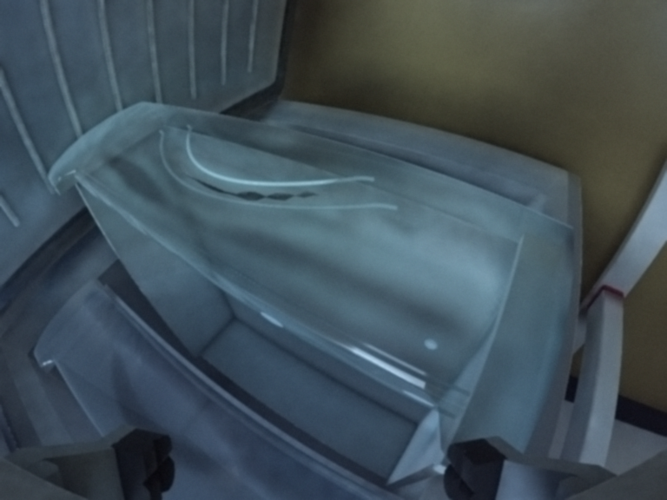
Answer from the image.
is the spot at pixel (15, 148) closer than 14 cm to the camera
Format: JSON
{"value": false}
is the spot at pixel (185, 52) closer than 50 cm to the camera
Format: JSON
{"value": true}
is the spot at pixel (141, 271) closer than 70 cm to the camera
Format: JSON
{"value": true}
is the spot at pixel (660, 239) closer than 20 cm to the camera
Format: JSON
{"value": false}
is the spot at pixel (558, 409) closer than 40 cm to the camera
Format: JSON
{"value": true}
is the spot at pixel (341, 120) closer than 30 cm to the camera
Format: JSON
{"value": false}
